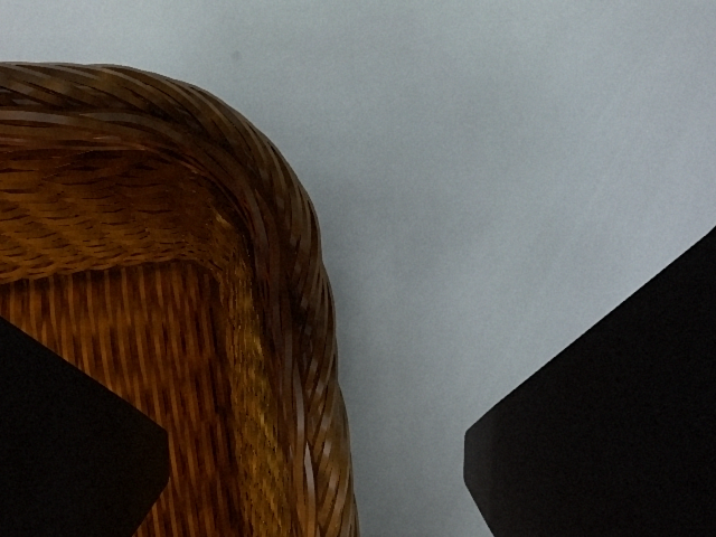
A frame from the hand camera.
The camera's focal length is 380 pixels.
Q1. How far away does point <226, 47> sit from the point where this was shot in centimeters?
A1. Along the camera's viewing axis, point <226, 47> is 15.4 cm out.

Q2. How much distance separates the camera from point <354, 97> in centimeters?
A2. The camera is separated from point <354, 97> by 17.8 cm.

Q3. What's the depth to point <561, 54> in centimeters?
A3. From the lens, point <561, 54> is about 22.7 cm away.

